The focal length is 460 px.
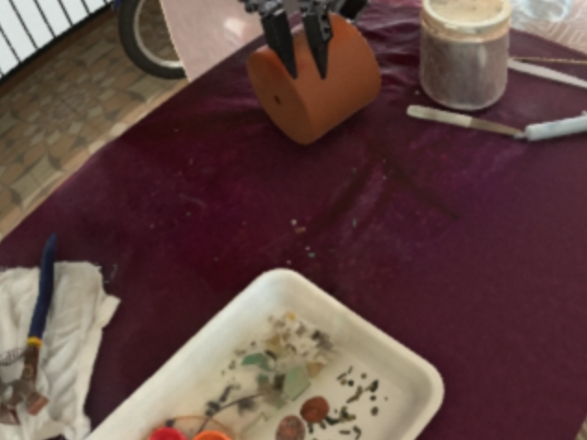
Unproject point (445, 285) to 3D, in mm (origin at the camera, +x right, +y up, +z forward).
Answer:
(128, -57, 375)

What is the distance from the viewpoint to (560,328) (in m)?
0.327

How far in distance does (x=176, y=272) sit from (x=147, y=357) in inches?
3.56

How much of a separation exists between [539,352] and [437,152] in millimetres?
234

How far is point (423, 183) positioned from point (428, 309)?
0.449 feet

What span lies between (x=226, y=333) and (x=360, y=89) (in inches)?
10.72

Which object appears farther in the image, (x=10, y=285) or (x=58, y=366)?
(x=10, y=285)

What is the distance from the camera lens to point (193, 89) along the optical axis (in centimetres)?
62.4

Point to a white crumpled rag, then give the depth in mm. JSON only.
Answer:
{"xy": [76, 337], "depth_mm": 412}

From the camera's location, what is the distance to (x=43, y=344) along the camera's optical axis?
406 mm

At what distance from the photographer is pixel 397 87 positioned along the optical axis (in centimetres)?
53.6

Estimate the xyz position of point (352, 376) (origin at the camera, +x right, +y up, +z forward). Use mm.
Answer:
(45, -122, 343)

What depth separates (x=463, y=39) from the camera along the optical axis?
1.369 ft

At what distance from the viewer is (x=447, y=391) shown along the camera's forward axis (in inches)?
12.70

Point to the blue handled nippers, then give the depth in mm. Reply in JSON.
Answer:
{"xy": [37, 402], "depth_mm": 354}

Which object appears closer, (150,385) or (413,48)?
(150,385)

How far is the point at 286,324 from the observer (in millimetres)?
382

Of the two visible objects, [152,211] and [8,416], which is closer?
[8,416]

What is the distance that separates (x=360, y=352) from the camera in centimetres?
35.2
